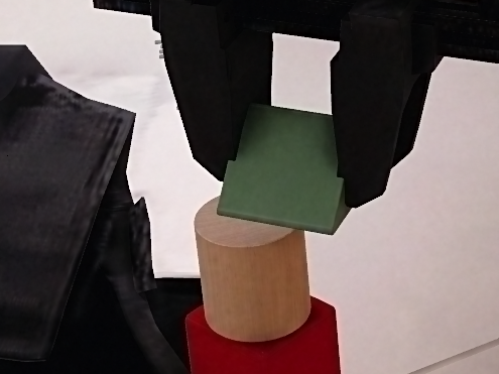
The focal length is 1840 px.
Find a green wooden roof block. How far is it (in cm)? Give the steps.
Position in the image: (270, 191)
Endpoints: (280, 226), (301, 110)
Apparent size = √((301 - 280)² + (226 - 110)²) = 118 px
Real size ≈ 2.8 cm
Depth = focal length · real size / apparent size = 1840 · 2.8 / 118 = 43.7 cm
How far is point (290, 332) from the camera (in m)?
0.479
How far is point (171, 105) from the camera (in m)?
0.968
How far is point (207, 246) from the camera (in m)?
0.468
